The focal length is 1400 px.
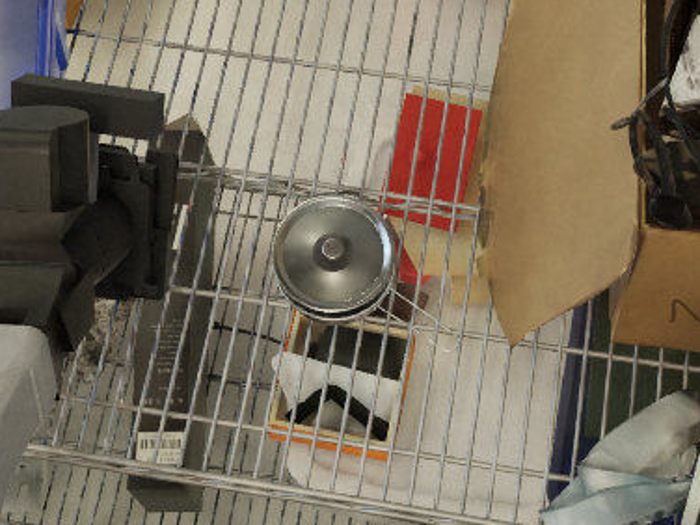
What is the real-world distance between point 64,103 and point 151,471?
36.0 centimetres

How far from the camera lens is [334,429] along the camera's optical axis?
4.913 ft

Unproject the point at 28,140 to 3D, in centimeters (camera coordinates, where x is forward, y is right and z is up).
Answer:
(76.5, -17.6, 6.7)

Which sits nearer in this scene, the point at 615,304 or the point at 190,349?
the point at 615,304

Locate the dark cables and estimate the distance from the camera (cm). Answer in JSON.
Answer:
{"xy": [689, 177], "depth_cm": 93.5}

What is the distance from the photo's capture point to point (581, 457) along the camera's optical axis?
1484 mm

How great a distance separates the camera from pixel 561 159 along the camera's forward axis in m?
1.087

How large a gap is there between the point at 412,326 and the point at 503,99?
0.217 m

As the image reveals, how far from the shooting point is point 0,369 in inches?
27.33

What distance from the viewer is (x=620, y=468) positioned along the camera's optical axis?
107.6 centimetres

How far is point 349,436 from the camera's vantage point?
1468 mm

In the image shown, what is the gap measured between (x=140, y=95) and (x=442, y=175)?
0.617 meters

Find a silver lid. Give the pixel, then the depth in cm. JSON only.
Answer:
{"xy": [317, 267], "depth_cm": 111.6}

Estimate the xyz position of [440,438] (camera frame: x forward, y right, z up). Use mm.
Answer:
(1528, 98, -190)

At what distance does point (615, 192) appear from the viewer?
3.222ft

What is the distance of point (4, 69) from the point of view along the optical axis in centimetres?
121.8

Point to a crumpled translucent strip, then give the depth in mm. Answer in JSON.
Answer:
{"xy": [604, 512], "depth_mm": 1035}

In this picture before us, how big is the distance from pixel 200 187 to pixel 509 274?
0.685 m

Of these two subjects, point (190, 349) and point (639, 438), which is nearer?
point (639, 438)
